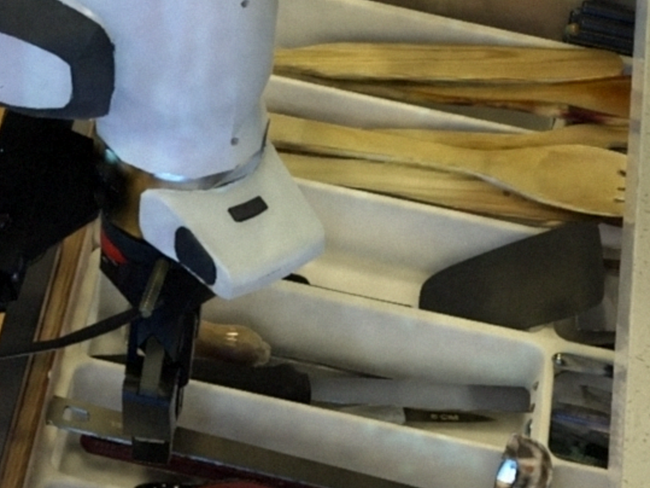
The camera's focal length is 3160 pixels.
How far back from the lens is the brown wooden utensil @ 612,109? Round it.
I'd estimate 2.0 m.
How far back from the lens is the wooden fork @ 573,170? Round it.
I'd estimate 2.0 m.
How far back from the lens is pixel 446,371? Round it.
I'd estimate 1.9 m.
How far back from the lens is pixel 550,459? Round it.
I'd estimate 1.7 m.
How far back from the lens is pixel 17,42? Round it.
I'd estimate 1.5 m.
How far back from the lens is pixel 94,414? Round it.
I'd estimate 1.8 m.
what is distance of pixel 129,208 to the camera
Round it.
1.6 m or so.
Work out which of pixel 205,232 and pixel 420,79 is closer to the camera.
Pixel 205,232, by the look of it.
